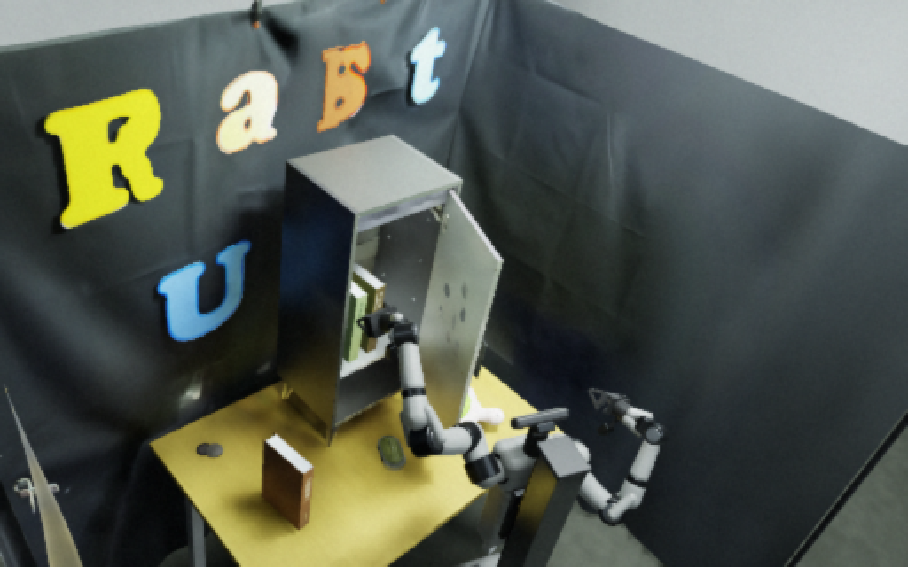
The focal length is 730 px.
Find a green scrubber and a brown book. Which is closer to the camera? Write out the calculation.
Green scrubber: pixel (394, 463), depth: about 243.7 cm
Brown book: pixel (295, 505), depth: about 215.0 cm
Comparison: 215.0 < 243.7
Answer: brown book
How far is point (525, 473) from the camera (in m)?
2.150
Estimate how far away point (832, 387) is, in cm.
246.1
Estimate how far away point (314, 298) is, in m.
2.187
